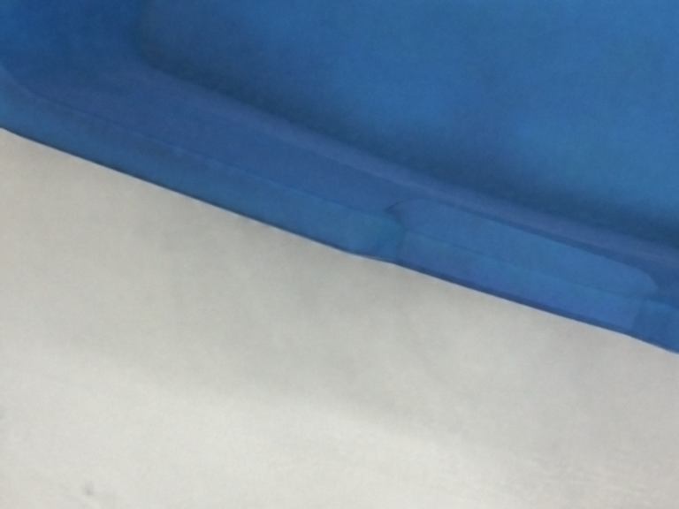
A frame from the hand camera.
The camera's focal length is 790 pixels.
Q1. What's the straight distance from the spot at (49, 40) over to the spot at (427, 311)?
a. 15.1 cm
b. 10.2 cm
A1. a

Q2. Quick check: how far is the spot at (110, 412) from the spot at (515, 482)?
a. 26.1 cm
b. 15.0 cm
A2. b

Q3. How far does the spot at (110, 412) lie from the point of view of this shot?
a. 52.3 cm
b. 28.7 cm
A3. b

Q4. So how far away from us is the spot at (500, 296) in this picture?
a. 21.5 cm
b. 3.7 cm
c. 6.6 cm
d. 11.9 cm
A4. a

